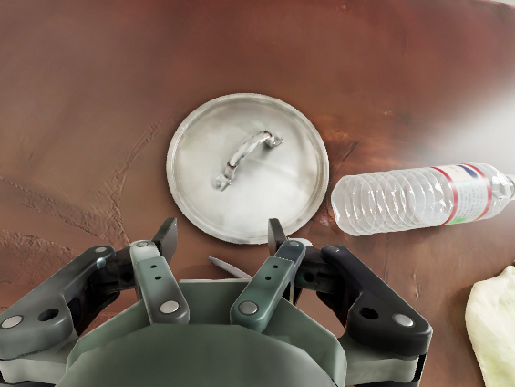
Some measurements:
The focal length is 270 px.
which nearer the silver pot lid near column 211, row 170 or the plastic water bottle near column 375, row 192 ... the plastic water bottle
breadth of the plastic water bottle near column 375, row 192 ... 6 cm
